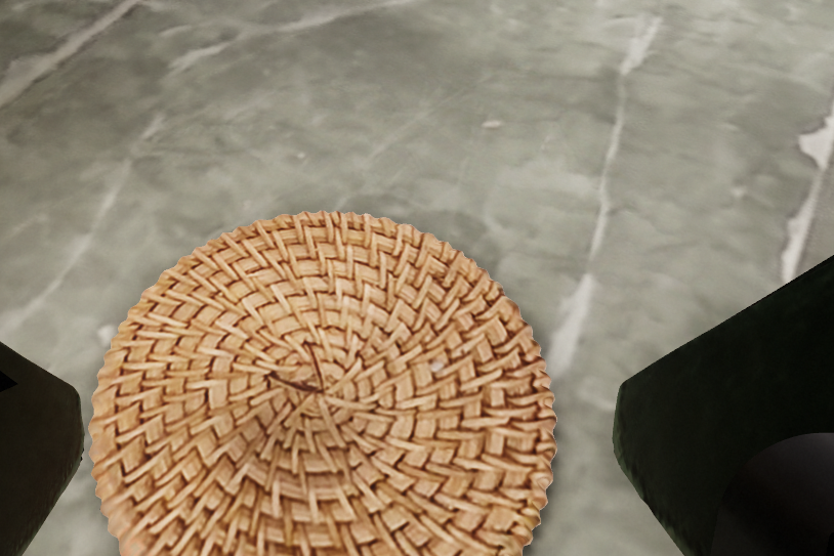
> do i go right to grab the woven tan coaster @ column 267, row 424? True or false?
False
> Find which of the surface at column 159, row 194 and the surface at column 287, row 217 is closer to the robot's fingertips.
The surface at column 287, row 217
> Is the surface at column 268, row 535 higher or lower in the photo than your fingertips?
Lower
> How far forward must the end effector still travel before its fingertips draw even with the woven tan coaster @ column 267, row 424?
Around 0.035 m
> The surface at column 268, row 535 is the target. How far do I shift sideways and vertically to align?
Left: 0.016 m, down: 0.046 m
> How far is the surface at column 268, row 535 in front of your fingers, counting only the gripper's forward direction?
Around 0.018 m
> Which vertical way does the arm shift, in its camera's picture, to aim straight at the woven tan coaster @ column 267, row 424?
Down
